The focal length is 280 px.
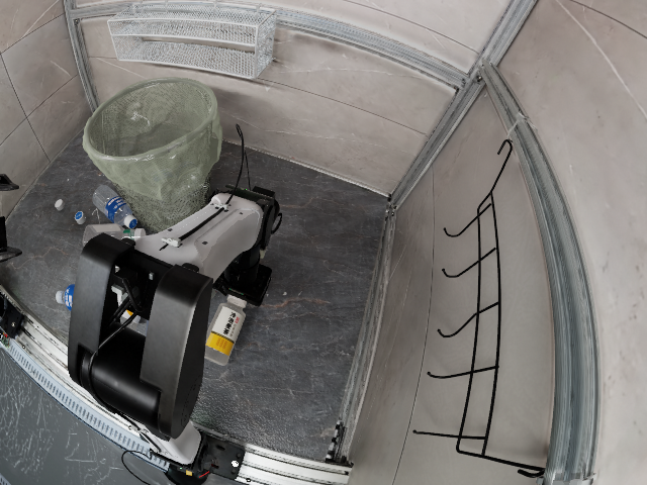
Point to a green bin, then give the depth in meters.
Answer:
(155, 171), 0.391 meters

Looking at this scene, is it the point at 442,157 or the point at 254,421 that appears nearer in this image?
the point at 254,421

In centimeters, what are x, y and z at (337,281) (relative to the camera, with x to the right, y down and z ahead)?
(3.2, 9.1, 65.0)

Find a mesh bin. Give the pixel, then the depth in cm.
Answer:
[143, 222], 56.1 cm

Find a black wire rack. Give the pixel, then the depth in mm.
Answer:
(538,469), 114 mm

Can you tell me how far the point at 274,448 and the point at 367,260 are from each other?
0.484 meters

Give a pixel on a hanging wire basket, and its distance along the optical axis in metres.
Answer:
(117, 34), 0.422 metres

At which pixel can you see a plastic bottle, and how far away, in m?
(221, 340), 0.473 m

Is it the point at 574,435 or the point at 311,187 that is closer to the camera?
the point at 574,435

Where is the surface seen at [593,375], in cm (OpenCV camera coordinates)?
(18.4, 9.1, 11.2)

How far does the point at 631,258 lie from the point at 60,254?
3.270 ft

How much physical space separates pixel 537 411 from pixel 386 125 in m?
0.672

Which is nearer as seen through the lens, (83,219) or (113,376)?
(113,376)

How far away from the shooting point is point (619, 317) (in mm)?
122

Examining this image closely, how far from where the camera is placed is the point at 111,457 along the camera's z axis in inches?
13.00

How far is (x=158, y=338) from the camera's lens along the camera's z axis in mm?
135

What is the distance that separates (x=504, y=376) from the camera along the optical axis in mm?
226

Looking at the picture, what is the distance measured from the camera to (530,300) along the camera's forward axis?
23.5cm

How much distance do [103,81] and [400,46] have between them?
1015 mm

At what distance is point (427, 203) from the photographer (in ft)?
2.092

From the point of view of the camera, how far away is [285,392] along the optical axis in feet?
1.650

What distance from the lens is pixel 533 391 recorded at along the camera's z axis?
180mm
